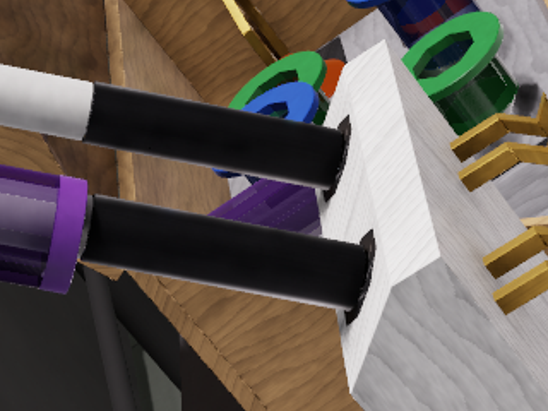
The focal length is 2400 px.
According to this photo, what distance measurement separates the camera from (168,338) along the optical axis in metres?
2.202

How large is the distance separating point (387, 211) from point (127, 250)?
0.067 metres

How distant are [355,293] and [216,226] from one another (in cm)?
3.9

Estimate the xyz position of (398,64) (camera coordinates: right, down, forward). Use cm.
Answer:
(3.5, -4.0, 67.8)

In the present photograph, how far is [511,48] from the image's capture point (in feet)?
2.796

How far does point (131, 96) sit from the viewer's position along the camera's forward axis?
0.651 meters

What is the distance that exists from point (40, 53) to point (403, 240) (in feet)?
0.954

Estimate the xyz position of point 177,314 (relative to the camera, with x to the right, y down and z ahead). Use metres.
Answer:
(-0.030, 0.034, 0.748)

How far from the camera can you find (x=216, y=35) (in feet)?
3.106

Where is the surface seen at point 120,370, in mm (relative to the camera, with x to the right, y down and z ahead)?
(-125, 135, 1959)

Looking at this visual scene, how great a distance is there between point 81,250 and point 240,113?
86mm

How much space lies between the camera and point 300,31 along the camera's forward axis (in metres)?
0.949

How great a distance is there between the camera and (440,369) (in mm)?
587

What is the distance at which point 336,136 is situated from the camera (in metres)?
0.662

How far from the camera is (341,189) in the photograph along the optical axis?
25.66 inches

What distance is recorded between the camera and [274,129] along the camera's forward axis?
0.657 meters
